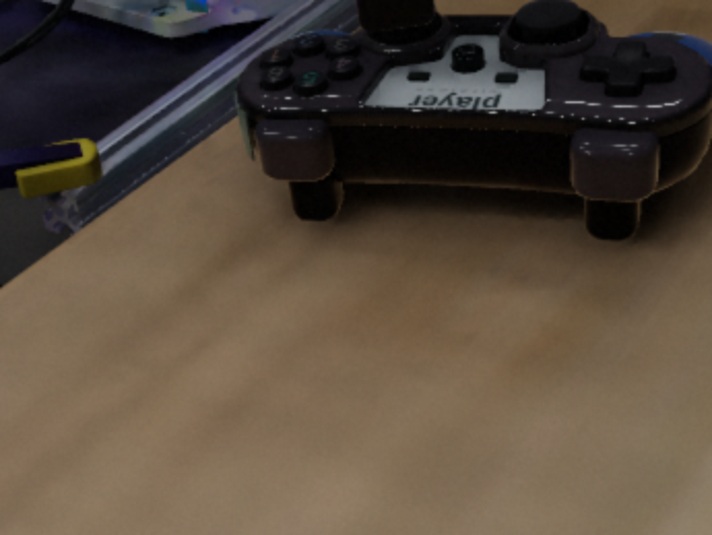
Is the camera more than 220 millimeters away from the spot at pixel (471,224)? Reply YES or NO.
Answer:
YES
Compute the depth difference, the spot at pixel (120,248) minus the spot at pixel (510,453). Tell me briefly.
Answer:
Around 93 millimeters deeper.
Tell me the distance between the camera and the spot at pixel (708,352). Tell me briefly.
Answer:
341 millimeters from the camera.
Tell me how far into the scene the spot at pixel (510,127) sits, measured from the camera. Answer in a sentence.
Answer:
The depth is 375 millimeters.
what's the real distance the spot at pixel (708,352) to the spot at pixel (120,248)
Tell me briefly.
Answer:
177 millimeters
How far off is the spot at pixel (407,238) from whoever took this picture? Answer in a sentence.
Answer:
The camera is 399 millimeters from the spot at pixel (407,238).
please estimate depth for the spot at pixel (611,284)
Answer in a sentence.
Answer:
It's 370 millimeters away.
